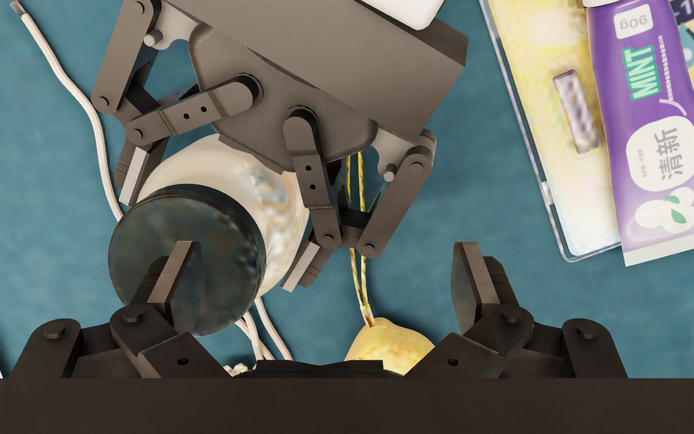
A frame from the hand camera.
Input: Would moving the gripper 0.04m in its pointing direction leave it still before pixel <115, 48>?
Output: yes
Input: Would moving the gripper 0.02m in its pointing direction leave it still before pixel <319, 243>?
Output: yes
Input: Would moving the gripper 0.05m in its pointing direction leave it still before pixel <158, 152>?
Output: yes
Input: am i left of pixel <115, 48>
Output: no
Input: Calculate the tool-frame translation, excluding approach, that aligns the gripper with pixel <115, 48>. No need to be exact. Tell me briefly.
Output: It's 3in left and 2in up.
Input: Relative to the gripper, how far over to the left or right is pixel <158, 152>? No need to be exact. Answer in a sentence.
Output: The TCP must translate sideways to align with pixel <158, 152>, by 3in left.
